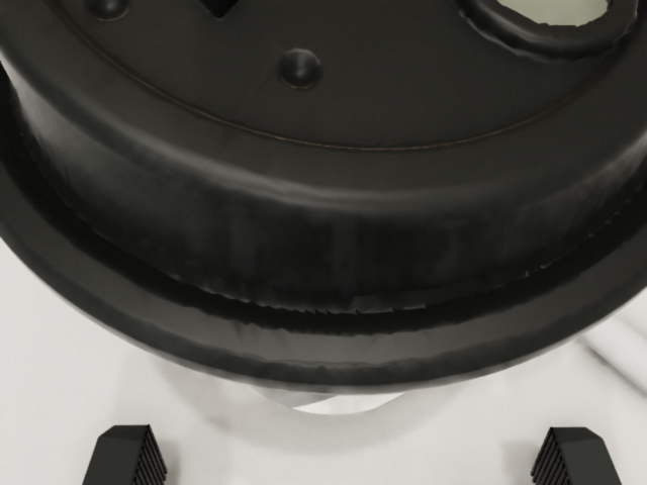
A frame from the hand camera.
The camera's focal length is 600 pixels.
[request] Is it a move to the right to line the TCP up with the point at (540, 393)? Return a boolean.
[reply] True
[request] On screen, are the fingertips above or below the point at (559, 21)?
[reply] Below
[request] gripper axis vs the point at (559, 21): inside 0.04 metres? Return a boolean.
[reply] False
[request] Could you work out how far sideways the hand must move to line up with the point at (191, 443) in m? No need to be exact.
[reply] Left by 0.03 metres
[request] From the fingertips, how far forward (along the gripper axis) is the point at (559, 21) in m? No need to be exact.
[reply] 0.03 metres
